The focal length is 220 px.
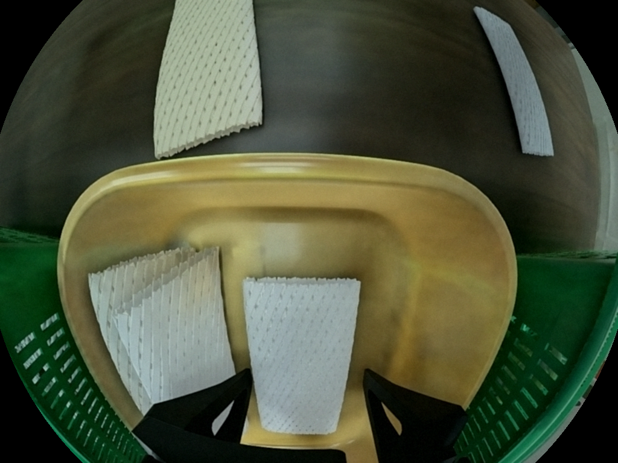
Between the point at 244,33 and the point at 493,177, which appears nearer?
the point at 244,33

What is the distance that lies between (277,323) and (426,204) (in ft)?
0.282

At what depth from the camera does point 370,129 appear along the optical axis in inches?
4.12

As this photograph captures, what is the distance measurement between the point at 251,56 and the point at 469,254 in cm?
13.2

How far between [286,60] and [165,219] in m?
0.102

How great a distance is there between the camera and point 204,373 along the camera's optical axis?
88 mm

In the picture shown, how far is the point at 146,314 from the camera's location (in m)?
0.062

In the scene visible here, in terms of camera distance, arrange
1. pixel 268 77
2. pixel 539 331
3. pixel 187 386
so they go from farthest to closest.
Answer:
pixel 268 77 > pixel 187 386 > pixel 539 331

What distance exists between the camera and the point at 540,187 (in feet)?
0.387

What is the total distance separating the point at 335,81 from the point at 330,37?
3.3 cm

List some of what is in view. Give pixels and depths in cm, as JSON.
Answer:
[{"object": "white foam net", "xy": [303, 339], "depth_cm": 10.7}]

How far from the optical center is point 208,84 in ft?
0.280

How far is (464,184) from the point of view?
4.3 centimetres

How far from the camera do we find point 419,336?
0.326ft

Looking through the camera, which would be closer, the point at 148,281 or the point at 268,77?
the point at 148,281

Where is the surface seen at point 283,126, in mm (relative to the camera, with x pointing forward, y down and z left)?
(102, -52, 12)

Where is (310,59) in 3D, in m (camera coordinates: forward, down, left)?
(0.096, -0.093, -0.001)

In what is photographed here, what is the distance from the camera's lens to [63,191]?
94 millimetres
